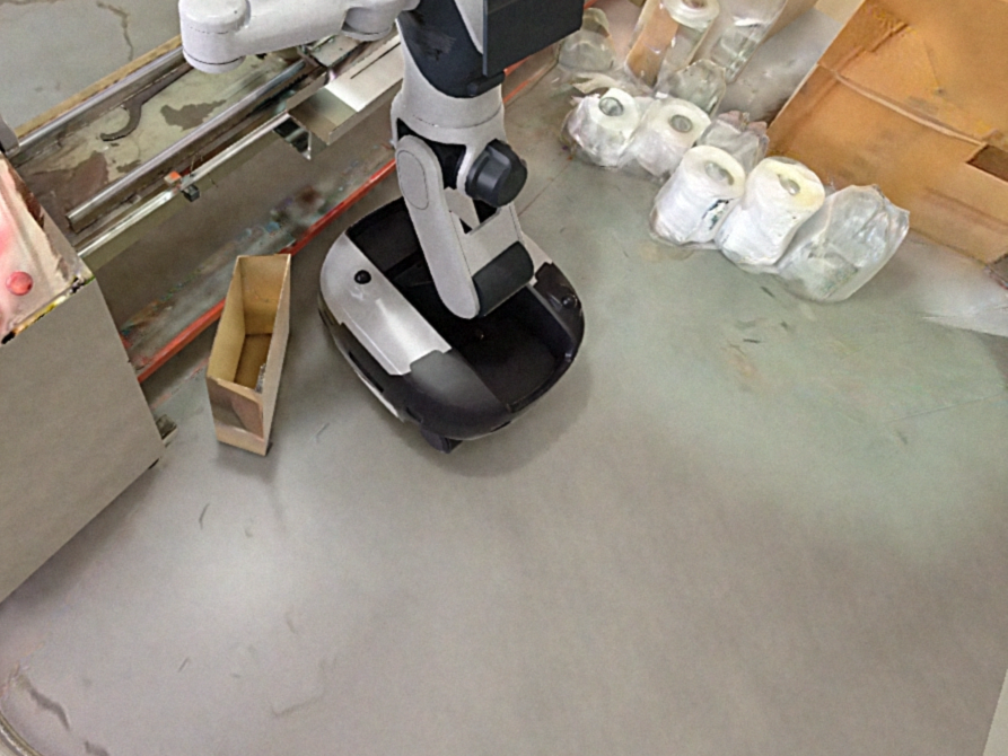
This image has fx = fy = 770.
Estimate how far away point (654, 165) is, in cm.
289.4
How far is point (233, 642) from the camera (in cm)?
190.0
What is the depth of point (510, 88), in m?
3.096
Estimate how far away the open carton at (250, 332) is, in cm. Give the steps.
True size ~ 54.1 cm
Opposite edges: (229, 444), (265, 255)
Apparent size = sqrt((265 - 229)**2 + (444 - 255)**2) = 192 px
Depth = focal length * true size / apparent size = 770 * 54.1 / 192 = 217.0 cm
